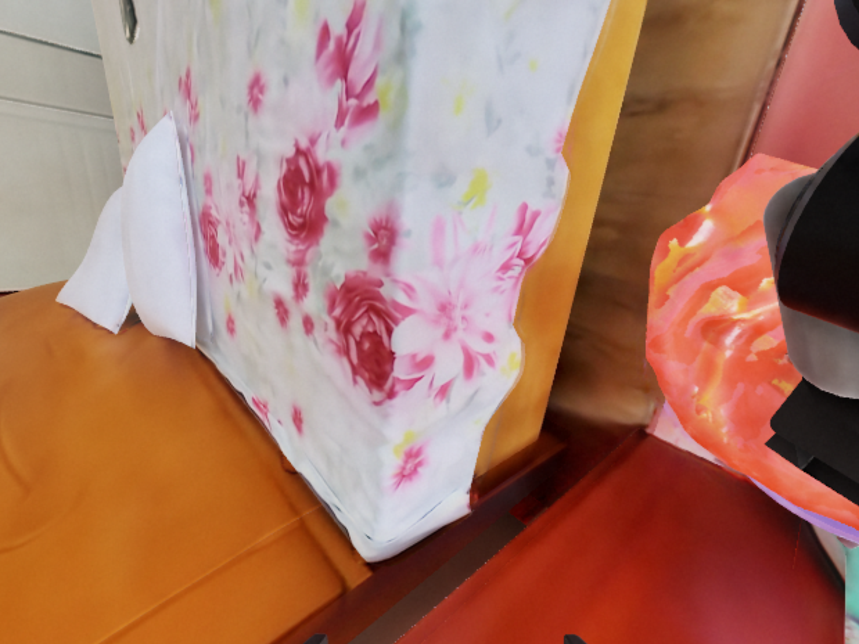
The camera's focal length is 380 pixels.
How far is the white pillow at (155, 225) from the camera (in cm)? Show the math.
Actual size ≈ 41.4 cm
Endpoints: (145, 135), (168, 337)
Size in pixels = √((168 - 145)² + (337 - 135)²) = 203 px
Distance from the camera = focal length × actual size / size in pixels = 380 × 41.4 / 203 = 77.5 cm
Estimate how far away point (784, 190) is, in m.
0.120
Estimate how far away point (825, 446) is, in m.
0.180
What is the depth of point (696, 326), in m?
0.369
